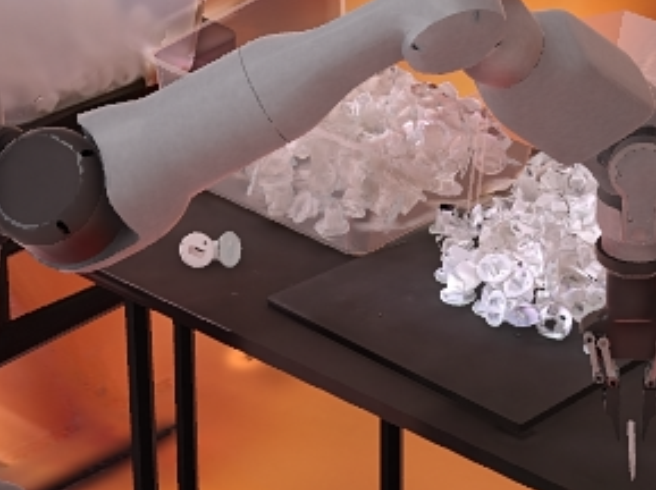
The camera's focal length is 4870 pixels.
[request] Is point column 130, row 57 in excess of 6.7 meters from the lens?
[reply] No.
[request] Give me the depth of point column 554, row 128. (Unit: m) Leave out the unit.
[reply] 4.06
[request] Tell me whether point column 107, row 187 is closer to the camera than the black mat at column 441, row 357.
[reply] Yes.
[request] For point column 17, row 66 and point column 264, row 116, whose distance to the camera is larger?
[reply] point column 17, row 66
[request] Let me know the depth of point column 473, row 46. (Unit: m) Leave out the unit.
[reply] 3.89
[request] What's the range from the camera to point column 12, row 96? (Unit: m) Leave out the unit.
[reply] 4.96
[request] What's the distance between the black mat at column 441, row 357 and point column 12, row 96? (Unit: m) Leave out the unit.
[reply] 0.67
